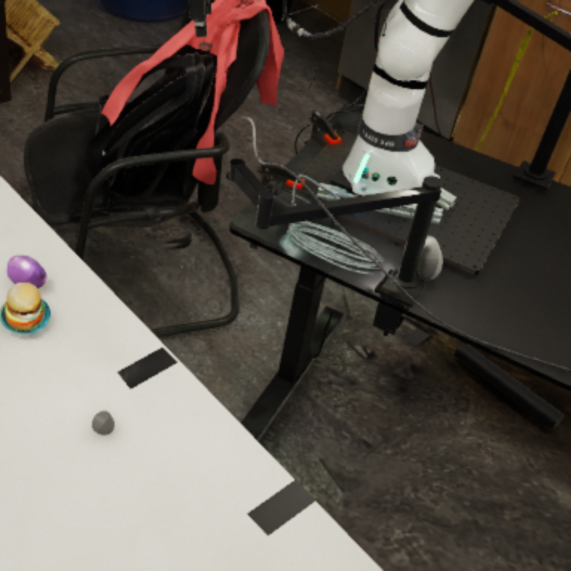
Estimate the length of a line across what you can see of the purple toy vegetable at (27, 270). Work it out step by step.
Physical span: about 7.4 cm
Edges: (7, 267), (45, 274)
Span in pixels = sqrt((45 - 7)^2 + (274 - 267)^2) = 39 px
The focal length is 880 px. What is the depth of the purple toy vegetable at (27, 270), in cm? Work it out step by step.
Distance = focal length * physical span / span in pixels = 880 * 7.4 / 39 = 167.0 cm
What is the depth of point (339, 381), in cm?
264.7
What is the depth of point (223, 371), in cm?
264.3
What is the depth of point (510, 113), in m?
3.164
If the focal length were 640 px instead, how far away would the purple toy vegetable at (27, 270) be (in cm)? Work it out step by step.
Distance = focal length * physical span / span in pixels = 640 * 7.4 / 39 = 121.4 cm
